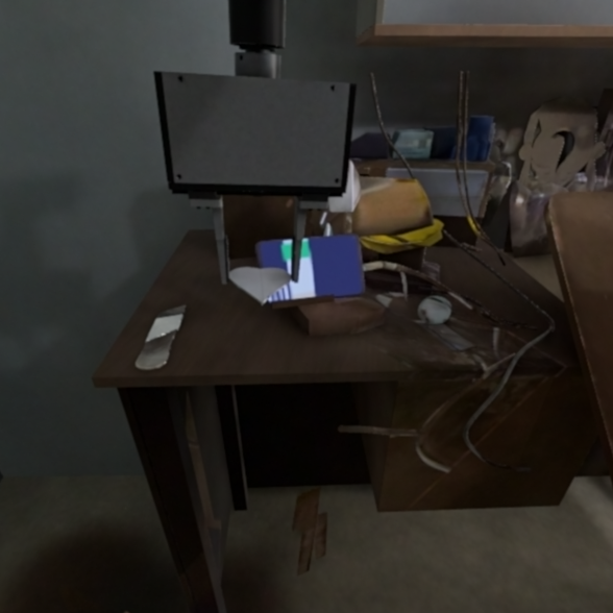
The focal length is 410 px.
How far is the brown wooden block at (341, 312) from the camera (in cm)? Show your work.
Physical size ≈ 11.4 cm
Endpoints: (294, 317), (385, 309)
Size in the image = sqrt((385 - 294)^2 + (317 - 309)^2) = 91 px
Depth = focal length * physical size / size in the image = 410 * 11.4 / 91 = 51.4 cm
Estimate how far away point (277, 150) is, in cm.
33.5
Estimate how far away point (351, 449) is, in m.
1.17
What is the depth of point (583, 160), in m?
0.79
